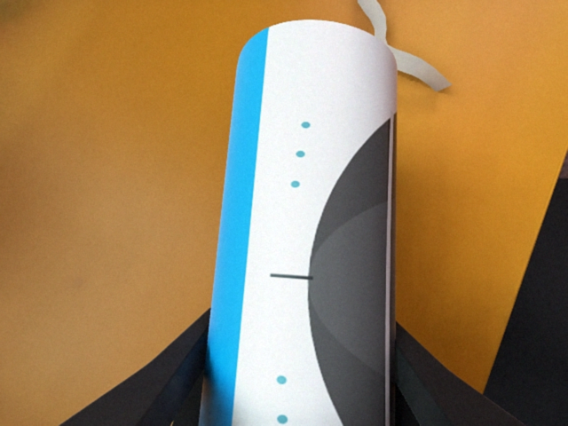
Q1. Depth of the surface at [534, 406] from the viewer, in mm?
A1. 421

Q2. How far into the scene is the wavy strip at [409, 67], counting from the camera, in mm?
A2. 177

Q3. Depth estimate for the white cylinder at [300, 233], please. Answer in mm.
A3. 72

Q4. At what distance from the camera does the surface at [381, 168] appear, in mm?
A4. 82

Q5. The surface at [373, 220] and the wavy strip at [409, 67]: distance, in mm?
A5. 134

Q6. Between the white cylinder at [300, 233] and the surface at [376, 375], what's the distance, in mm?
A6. 34

